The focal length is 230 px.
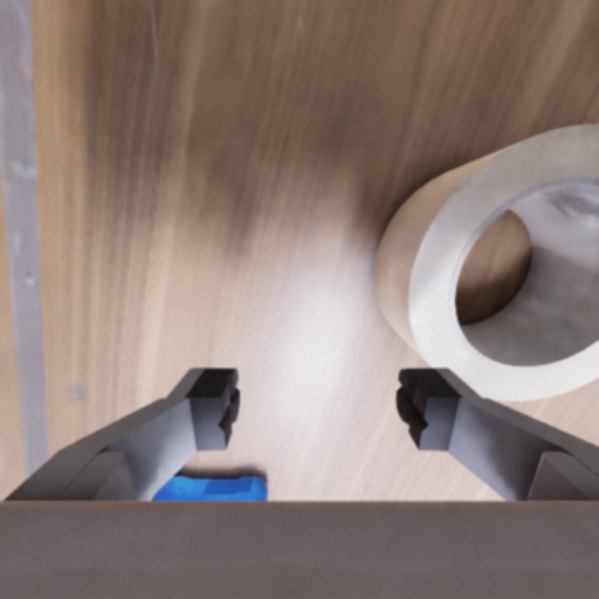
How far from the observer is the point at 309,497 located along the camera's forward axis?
0.655 feet

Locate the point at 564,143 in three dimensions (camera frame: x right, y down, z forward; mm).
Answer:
(95, -56, 84)

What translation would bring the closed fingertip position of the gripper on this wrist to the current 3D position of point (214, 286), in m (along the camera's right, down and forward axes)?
(-0.061, -0.038, 0.067)

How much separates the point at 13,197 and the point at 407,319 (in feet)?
0.74

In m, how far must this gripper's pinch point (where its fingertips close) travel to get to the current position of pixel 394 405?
0.12

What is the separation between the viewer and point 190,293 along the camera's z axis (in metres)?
0.15

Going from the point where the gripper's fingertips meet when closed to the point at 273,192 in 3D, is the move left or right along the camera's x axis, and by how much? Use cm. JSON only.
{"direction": "left", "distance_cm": 2.2}

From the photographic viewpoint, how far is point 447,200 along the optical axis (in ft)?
0.29

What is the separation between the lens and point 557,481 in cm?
4.1

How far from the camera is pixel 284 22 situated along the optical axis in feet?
0.37

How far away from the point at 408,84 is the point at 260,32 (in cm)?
7.8

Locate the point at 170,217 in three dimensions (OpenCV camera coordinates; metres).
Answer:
(-0.076, -0.049, 0.138)

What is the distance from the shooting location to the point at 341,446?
0.18 meters

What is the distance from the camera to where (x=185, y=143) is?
12.8 centimetres

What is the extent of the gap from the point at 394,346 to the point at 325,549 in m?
0.15

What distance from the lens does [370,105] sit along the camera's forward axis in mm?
123

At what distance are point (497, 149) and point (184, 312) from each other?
207 mm

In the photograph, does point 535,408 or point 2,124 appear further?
point 535,408

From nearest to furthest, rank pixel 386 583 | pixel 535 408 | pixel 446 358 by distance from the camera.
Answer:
pixel 386 583 < pixel 446 358 < pixel 535 408

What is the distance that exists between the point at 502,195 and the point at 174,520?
128 millimetres

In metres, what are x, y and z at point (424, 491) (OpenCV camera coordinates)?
(0.105, 0.162, 0.198)

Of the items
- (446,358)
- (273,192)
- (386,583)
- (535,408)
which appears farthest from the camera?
(535,408)

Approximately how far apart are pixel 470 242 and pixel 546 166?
0.116 feet

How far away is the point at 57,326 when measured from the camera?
0.16 m

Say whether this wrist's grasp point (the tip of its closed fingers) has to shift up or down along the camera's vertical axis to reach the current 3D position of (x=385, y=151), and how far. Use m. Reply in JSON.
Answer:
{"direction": "up", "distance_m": 0.111}

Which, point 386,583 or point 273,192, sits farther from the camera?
point 273,192

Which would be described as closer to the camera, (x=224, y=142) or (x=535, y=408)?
(x=224, y=142)
